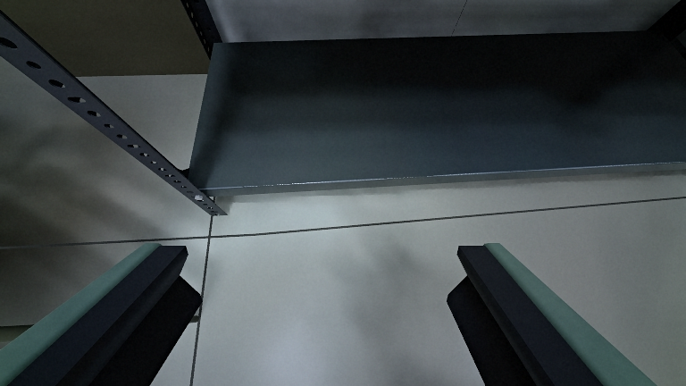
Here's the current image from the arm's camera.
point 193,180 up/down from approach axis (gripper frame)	11.2cm down
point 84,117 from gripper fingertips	32.8cm
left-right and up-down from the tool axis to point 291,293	9.2cm left and 32.0cm down
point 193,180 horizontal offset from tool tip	25.7cm left
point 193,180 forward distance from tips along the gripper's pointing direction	34.9cm
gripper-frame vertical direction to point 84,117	up
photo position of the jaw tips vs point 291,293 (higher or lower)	higher
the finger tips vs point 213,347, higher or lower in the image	higher
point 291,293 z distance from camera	49.1cm
